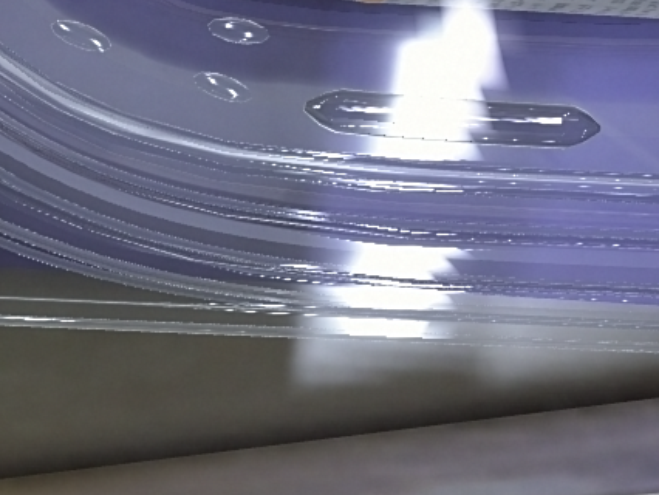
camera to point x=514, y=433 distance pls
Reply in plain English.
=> Its depth is about 15.3 centimetres.
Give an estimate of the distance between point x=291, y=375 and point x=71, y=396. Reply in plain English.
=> 3.4 centimetres or so.
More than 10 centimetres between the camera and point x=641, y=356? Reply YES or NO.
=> YES
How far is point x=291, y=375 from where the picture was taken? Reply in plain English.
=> About 15.2 centimetres.
